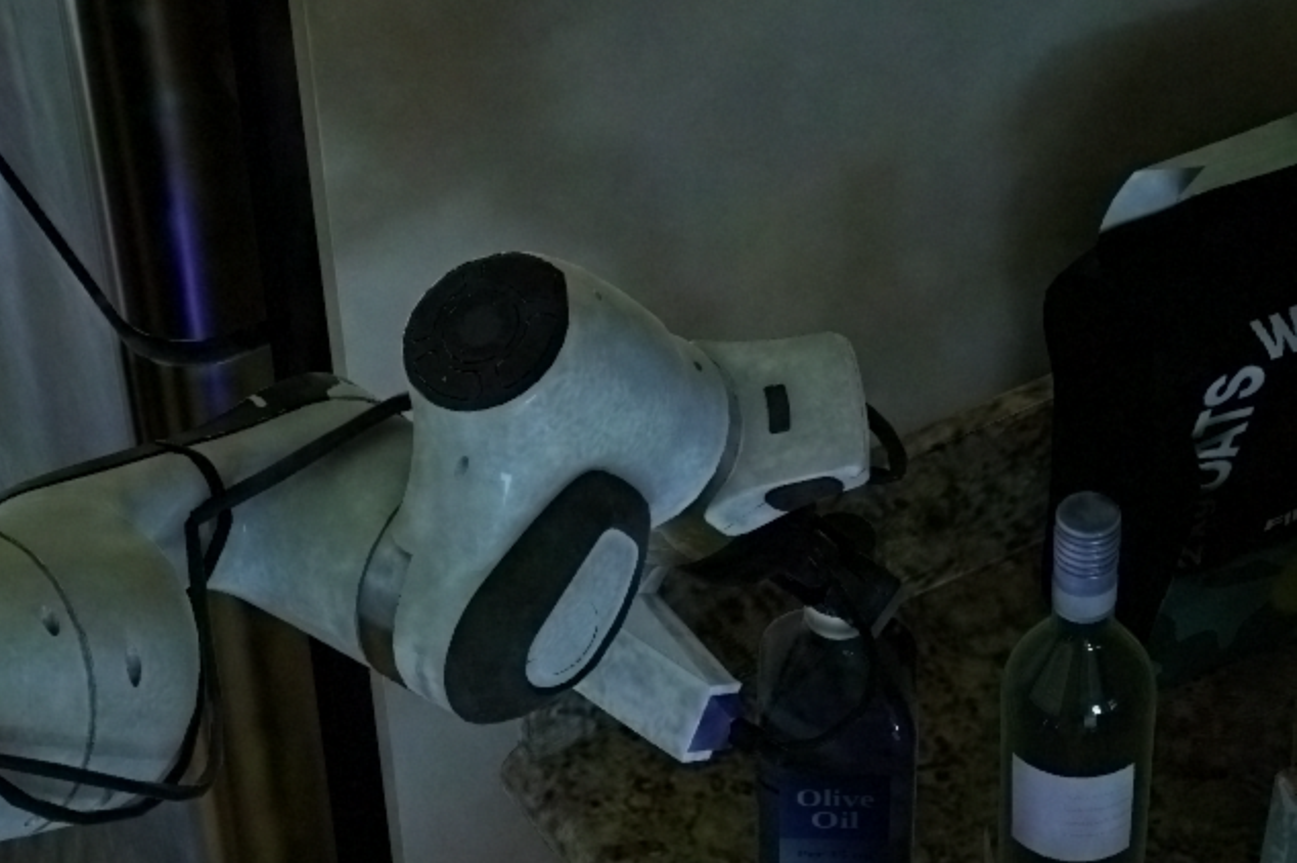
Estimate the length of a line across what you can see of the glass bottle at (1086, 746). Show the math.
Actual size ≈ 7.3 cm
Endpoints: (1000, 740), (1153, 752)
Apparent size = √((1153 − 1000)² + (752 − 740)²) = 153 px
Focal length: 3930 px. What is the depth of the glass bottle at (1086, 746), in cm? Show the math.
Depth = focal length × actual size / apparent size = 3930 × 7.3 / 153 = 187.5 cm
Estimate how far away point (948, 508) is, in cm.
218.7
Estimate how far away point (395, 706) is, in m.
2.089
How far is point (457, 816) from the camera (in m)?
2.168
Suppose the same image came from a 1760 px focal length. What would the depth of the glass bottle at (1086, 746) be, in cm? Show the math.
Depth = focal length × actual size / apparent size = 1760 × 7.3 / 153 = 84.0 cm
